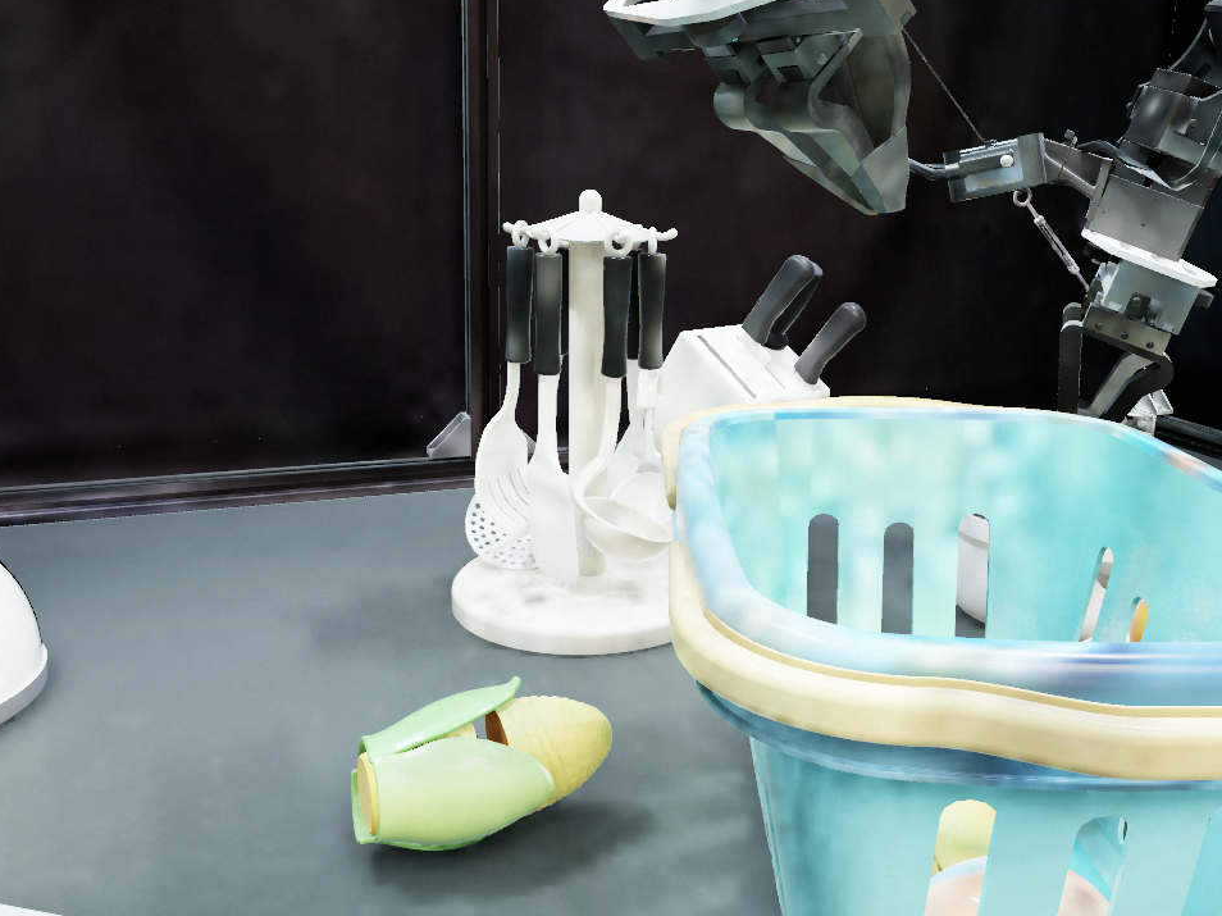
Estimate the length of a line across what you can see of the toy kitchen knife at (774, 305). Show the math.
True size ≈ 6.4 cm
Edges: (750, 353), (800, 256)
Apparent size = √((800 − 750)² + (353 − 256)²) = 109 px
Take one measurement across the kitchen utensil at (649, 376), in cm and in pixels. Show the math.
True size ≈ 11.6 cm
Edges: (648, 459), (652, 226)
Apparent size = √((652 − 648)² + (459 − 226)²) = 233 px
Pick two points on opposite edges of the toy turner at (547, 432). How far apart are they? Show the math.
True size ≈ 16.2 cm
Edges: (538, 252), (555, 578)
Apparent size = √((555 − 538)² + (578 − 252)²) = 326 px
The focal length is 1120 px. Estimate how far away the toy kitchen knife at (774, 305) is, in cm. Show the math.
Distance from the camera = focal length × true size / apparent size = 1120 × 6.4 / 109 = 65.8 cm
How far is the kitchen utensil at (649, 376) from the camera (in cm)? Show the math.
Distance from the camera = focal length × true size / apparent size = 1120 × 11.6 / 233 = 55.8 cm
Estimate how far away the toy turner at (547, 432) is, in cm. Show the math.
Distance from the camera = focal length × true size / apparent size = 1120 × 16.2 / 326 = 55.7 cm
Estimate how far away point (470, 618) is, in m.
0.55
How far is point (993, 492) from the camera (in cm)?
46.0
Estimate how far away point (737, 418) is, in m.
0.44
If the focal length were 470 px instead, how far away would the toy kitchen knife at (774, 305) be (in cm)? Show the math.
Distance from the camera = focal length × true size / apparent size = 470 × 6.4 / 109 = 27.6 cm
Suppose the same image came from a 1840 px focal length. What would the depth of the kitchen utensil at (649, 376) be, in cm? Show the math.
Distance from the camera = focal length × true size / apparent size = 1840 × 11.6 / 233 = 91.6 cm
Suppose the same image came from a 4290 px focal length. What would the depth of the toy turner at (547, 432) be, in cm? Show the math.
Distance from the camera = focal length × true size / apparent size = 4290 × 16.2 / 326 = 213.2 cm
